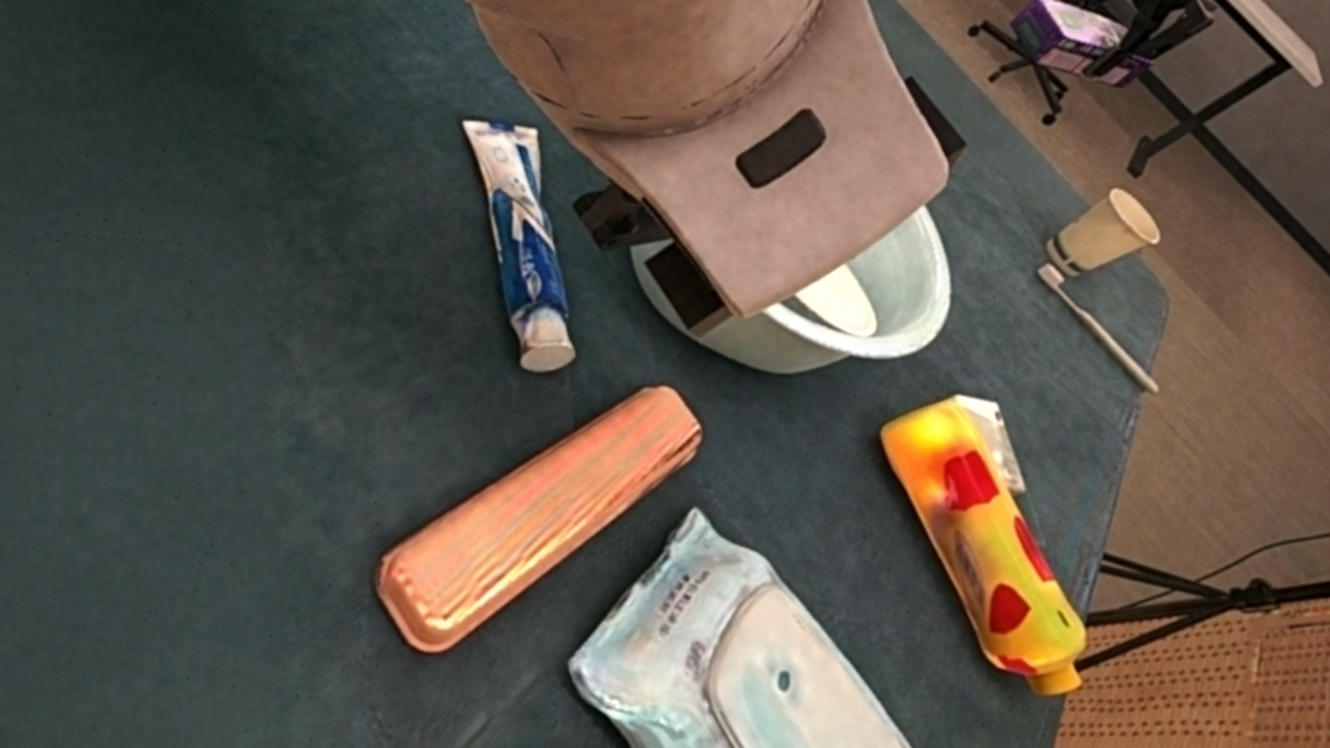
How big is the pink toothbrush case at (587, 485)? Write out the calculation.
True span ~ 19.3 cm
Endpoints: (393, 616), (693, 415)
Span in pixels = sqrt((693 - 393)**2 + (616 - 415)**2) = 361 px
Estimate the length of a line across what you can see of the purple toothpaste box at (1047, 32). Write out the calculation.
True span ~ 10.2 cm
Endpoints: (1011, 20), (1104, 51)
Span in pixels = sqrt((1104 - 1011)**2 + (51 - 20)**2) = 98 px
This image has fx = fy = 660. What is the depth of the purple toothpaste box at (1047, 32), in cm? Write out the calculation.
Depth = focal length * true span / span in pixels = 660 * 10.2 / 98 = 68.7 cm
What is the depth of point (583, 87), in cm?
14.8
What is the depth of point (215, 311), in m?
0.326
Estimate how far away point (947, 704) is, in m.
0.416
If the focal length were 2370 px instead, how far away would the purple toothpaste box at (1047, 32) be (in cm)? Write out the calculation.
Depth = focal length * true span / span in pixels = 2370 * 10.2 / 98 = 246.7 cm
